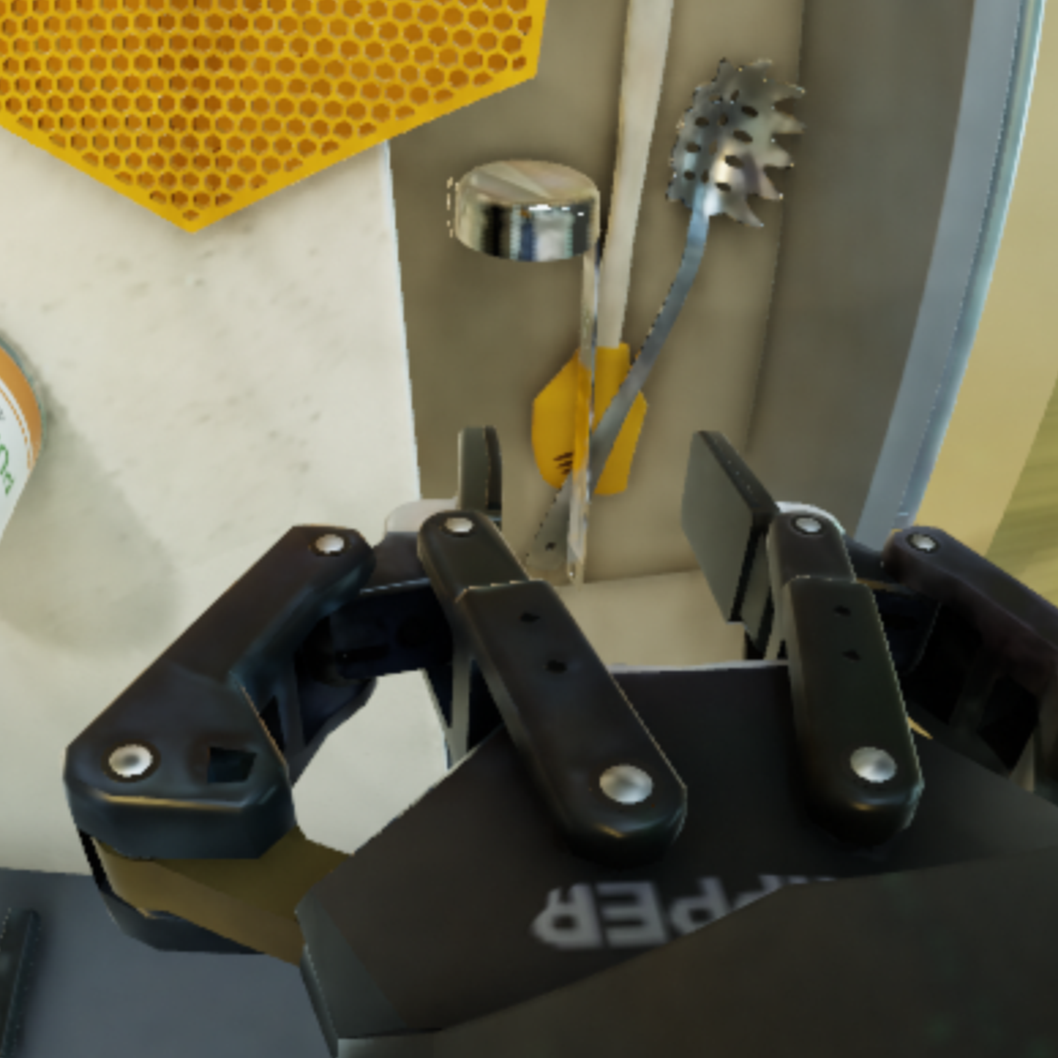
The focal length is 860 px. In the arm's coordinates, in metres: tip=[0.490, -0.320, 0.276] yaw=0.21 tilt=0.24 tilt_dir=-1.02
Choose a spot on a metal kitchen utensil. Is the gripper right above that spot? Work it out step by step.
Metal kitchen utensil: at (527, 208)
Where the gripper would land: (466, 115)
Gap right in the picture ~ 0.020 m
Gap up in the picture ~ -0.024 m
Picture right, in the arm's axes = (cos(yaw), sin(yaw)) = (cos(0.21), sin(0.21)) = (0.978, 0.208)
Picture up, in the arm's axes = (-sin(yaw), cos(yaw)) = (-0.208, 0.978)
Move = gap right * picture right + gap up * picture up = 0.020 * (0.978, 0.208) + (-0.024) * (-0.208, 0.978) = (0.025, -0.019) m
New position = tip + move = (0.490, -0.320) + (0.025, -0.019) = (0.515, -0.339) m
Distance to move = sqrt(0.025**2 + (-0.019)**2) = 0.031 m
Lined up (within 0.02 m)? 0.031 >= 0.02, so no
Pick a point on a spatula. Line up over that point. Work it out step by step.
Spatula: at (625, 214)
Where the gripper would land: (466, 115)
Gap right in the picture ~ 0.078 m
Gap up in the picture ~ -0.043 m
Picture right, in the arm's axes = (cos(yaw), sin(yaw)) = (cos(0.21), sin(0.21)) = (0.978, 0.208)
Picture up, in the arm's axes = (-sin(yaw), cos(yaw)) = (-0.208, 0.978)
Move = gap right * picture right + gap up * picture up = 0.078 * (0.978, 0.208) + (-0.043) * (-0.208, 0.978) = (0.085, -0.026) m
New position = tip + move = (0.490, -0.320) + (0.085, -0.026) = (0.575, -0.346) m
Distance to move = sqrt(0.085**2 + (-0.026)**2) = 0.089 m
Lined up to begin with (within 0.02 m)? 0.089 >= 0.02, so no
